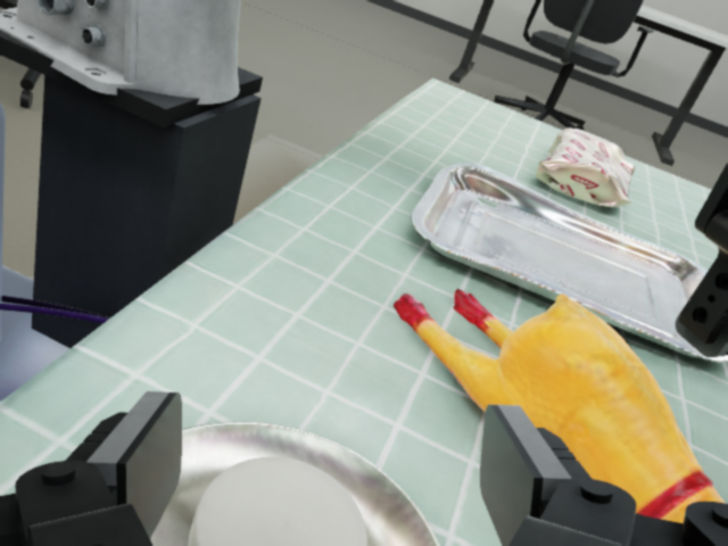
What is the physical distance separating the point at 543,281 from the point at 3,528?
0.41 metres

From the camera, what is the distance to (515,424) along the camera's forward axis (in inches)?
5.31

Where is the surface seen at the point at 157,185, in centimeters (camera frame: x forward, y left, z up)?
(58.6, 18.2, 7.7)

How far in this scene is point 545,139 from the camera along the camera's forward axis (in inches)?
33.84

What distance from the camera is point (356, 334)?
14.84 inches

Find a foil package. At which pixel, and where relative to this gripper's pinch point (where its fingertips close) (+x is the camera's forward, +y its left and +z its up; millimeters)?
[593, 159], offset (544, -247, 156)

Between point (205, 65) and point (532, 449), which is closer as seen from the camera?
point (532, 449)

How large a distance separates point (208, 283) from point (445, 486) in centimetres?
17.2

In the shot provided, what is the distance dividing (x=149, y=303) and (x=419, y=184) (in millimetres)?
314

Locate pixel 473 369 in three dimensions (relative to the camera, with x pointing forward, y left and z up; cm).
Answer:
(35.1, -5.8, -5.1)

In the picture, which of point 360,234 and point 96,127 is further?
point 96,127

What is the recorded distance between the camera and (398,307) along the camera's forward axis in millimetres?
411

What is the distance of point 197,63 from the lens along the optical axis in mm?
563

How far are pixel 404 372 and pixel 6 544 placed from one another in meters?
0.28

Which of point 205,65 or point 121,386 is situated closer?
point 121,386

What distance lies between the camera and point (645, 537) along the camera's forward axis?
104 mm

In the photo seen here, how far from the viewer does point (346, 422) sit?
316 millimetres

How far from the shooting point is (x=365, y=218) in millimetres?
505
